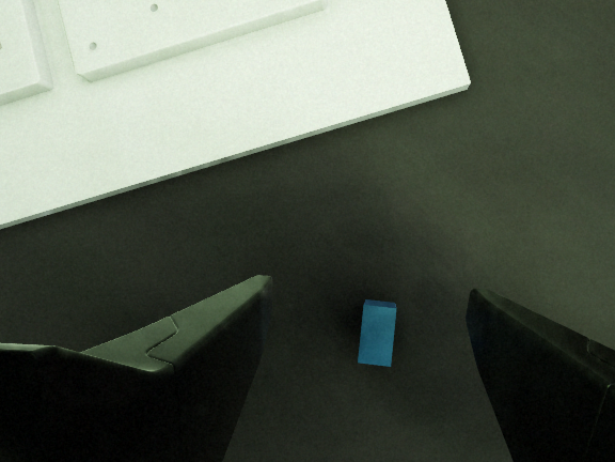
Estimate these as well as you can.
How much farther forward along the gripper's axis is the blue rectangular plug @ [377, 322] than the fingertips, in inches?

Still 1.1 inches.

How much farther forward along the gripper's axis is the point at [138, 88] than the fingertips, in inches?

Still 3.6 inches.

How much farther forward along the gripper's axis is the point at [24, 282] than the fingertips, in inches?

Still 2.7 inches.

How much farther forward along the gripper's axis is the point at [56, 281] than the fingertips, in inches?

Still 2.7 inches.

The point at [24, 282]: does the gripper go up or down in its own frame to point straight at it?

In the tool frame, the vertical direction toward the point at [24, 282] is down.

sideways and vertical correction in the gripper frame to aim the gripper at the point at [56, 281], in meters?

The alignment correction needed for the point at [56, 281] in the gripper's own frame is 0.137 meters to the left and 0.026 meters down.

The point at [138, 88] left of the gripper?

yes

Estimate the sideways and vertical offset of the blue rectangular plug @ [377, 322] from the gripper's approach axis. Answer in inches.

You'd move 0.2 inches to the right and 1.0 inches down.

